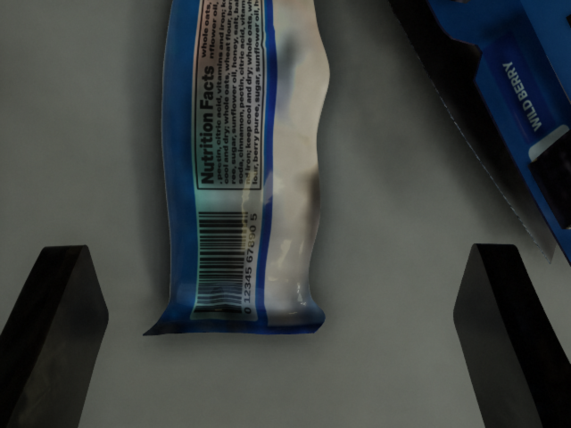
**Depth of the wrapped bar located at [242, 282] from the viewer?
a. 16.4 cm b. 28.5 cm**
a. 16.4 cm

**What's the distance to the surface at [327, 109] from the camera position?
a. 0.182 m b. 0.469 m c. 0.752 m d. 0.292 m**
a. 0.182 m

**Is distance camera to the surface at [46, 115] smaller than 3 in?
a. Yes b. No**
b. No

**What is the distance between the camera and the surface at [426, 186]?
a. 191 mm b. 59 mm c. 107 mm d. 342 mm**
a. 191 mm

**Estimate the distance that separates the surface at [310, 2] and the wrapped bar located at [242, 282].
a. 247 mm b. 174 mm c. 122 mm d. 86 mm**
d. 86 mm

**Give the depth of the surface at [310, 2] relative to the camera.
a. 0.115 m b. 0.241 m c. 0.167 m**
c. 0.167 m

